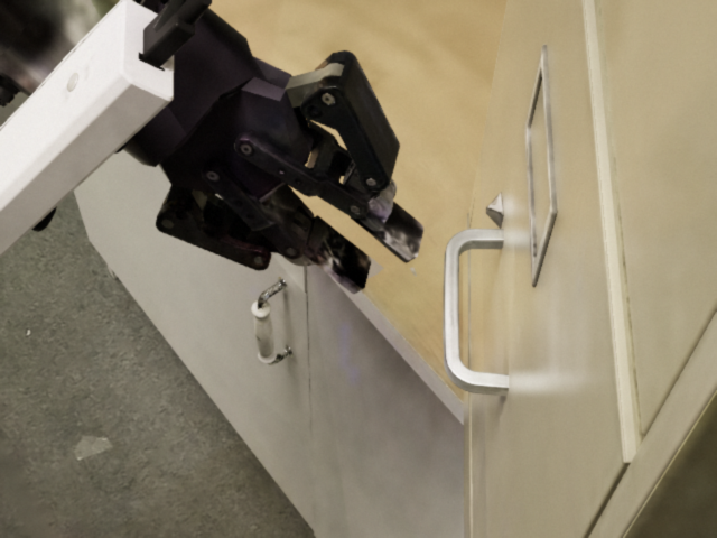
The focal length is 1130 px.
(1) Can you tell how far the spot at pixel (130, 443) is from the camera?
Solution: 173 centimeters
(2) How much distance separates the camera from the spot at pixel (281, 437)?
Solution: 141 centimeters
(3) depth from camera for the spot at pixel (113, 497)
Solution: 168 centimeters
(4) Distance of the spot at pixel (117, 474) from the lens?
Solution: 170 centimeters
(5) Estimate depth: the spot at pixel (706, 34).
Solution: 26 centimeters
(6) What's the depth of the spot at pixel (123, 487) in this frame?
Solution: 169 centimeters
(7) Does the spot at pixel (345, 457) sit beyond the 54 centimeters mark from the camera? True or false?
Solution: True
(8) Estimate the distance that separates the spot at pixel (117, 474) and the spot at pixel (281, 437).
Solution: 41 centimeters
